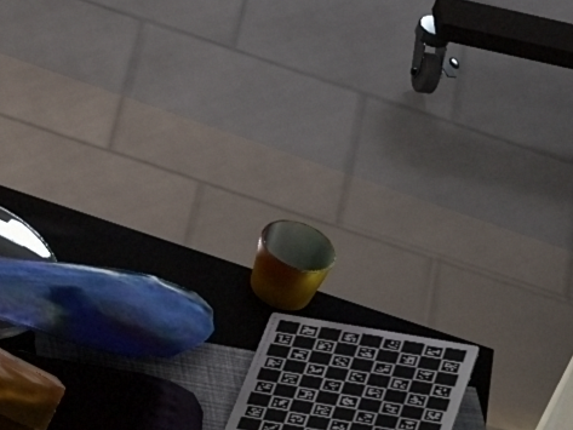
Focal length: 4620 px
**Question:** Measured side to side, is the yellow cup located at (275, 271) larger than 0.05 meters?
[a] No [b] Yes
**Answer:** b

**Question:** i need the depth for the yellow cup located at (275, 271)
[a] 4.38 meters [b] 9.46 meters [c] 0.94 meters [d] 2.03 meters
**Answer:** a

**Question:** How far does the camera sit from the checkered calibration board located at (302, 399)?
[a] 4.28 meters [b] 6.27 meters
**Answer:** a

